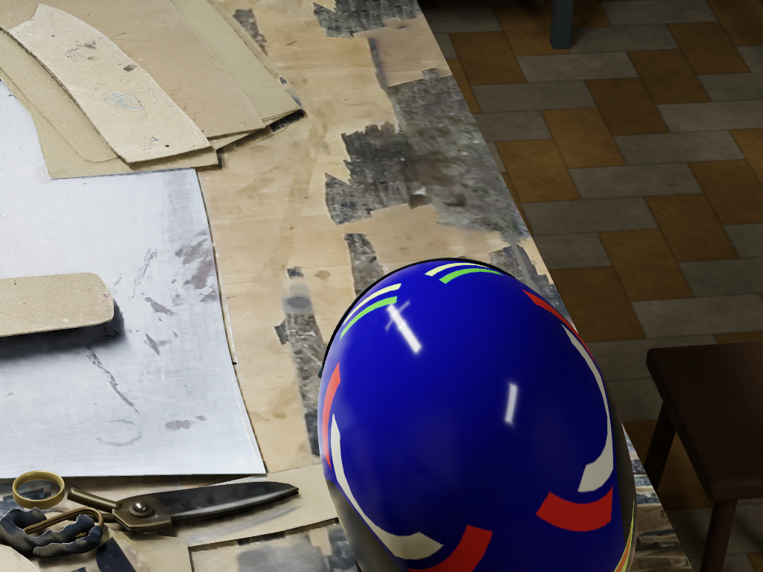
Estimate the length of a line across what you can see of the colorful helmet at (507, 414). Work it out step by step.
True size ≈ 24.1 cm
Opposite edges: (317, 414), (619, 414)
Size in the image = 619 - 317 = 302 px
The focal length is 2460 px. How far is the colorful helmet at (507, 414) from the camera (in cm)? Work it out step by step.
Depth = focal length * true size / size in the image = 2460 * 24.1 / 302 = 196.3 cm
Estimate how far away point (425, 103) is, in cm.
278.1
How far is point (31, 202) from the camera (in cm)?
256.2
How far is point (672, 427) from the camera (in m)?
3.206
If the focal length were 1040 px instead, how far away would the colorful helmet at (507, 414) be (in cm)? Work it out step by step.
Depth = focal length * true size / size in the image = 1040 * 24.1 / 302 = 83.0 cm
